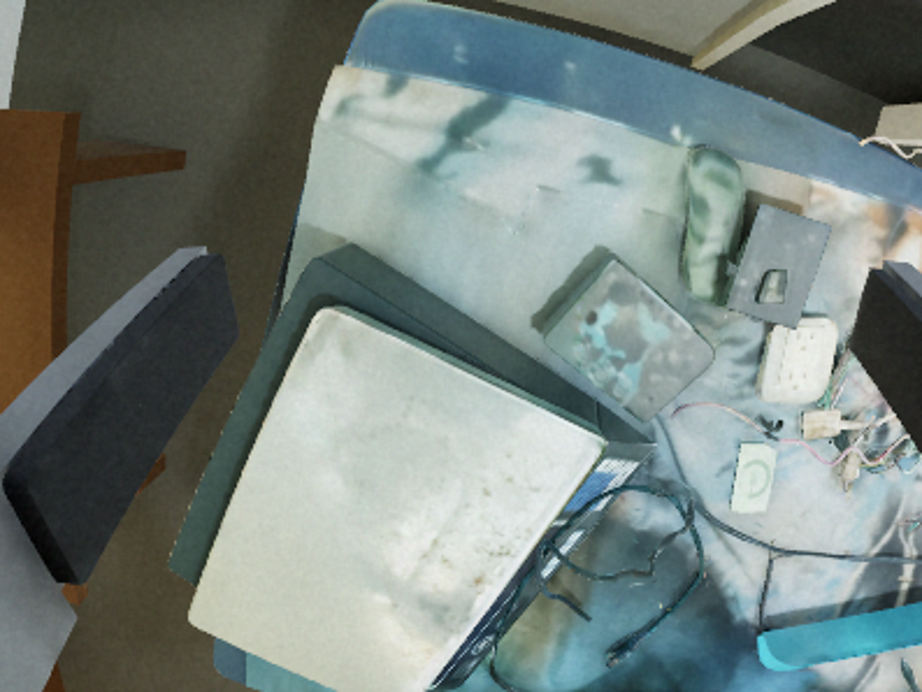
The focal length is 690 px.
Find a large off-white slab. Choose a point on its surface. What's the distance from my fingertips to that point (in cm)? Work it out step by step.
Where the fingertips would meet: pixel (546, 289), depth: about 8.3 cm
Large off-white slab: pixel (361, 570), depth: about 52.0 cm
Ahead = object depth - fingertip depth = 52.0 - 8.3 = 43.7 cm
Right of the fingertips: about -15.0 cm
Down from the fingertips: about 11.7 cm
Distance = sqrt(ahead^2 + right^2 + down^2) = sqrt(43.7^2 + (-15.0)^2 + 11.7^2) = 47.7 cm
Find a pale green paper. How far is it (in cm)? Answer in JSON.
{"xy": [753, 474], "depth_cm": 59.8}
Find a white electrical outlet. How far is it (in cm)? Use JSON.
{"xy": [783, 368], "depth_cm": 54.1}
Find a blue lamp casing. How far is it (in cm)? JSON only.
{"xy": [816, 637], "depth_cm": 62.2}
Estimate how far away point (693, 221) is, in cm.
50.1
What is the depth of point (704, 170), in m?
0.479
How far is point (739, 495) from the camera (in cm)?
60.6
